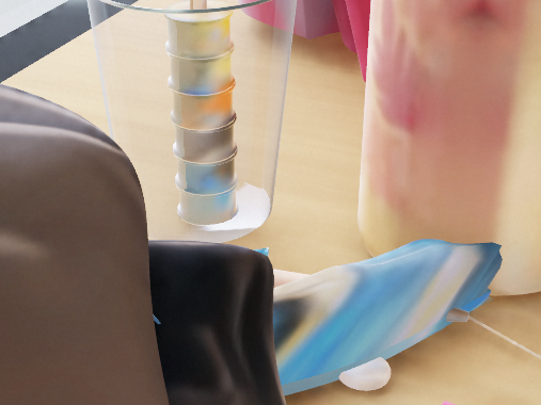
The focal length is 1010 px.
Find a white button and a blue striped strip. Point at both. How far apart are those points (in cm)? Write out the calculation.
White button: pixel (365, 374), depth ≈ 27.6 cm
Blue striped strip: pixel (368, 305), depth ≈ 27.7 cm
Offset in the image plane ≈ 1.9 cm
Depth offset = 27.7 − 27.6 = 0.1 cm
Distance = √(offset in the image plane² + depth offset²) = √(1.9² + 0.1²) = 1.9 cm
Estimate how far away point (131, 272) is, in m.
0.196
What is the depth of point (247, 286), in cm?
23.5
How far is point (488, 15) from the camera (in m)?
0.260
